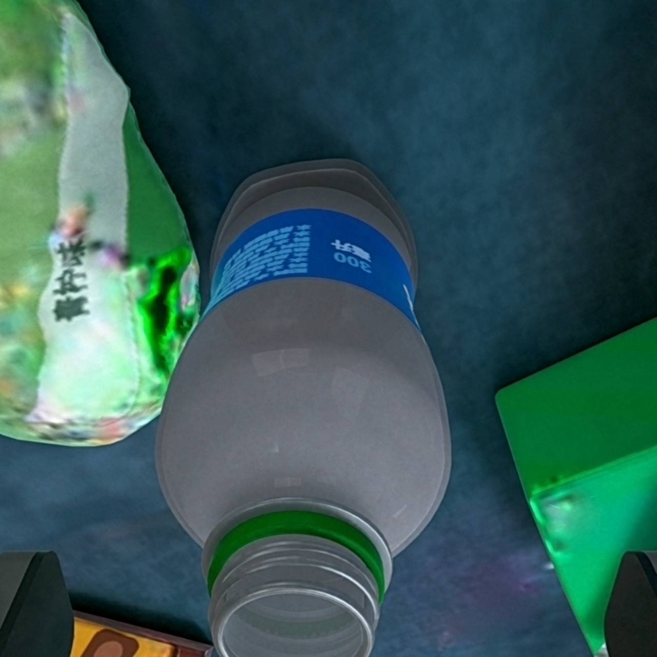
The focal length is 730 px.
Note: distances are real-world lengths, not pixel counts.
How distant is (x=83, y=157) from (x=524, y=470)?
0.164m

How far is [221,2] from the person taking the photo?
0.208 m

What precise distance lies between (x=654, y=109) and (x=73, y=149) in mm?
171

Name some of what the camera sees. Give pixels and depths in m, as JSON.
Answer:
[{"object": "plastic bottle", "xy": [272, 496], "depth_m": 0.121}]

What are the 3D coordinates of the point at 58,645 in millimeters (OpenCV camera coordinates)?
(-41, 48, 110)

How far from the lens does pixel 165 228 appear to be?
0.696ft

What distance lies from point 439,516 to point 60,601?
22.2 centimetres

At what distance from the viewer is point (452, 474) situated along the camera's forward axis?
29.9cm

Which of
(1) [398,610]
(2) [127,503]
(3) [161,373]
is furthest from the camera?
(1) [398,610]

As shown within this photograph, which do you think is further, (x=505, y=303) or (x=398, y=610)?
(x=398, y=610)

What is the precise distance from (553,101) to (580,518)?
131 millimetres

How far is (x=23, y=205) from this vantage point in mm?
192

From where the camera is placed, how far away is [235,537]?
4.56 inches

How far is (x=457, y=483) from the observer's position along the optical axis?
0.301m

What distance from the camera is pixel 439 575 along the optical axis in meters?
0.330

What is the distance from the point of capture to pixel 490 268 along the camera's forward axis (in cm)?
25.1

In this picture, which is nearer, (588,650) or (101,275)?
(101,275)

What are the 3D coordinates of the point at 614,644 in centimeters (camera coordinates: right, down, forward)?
(4.4, 4.9, 11.3)
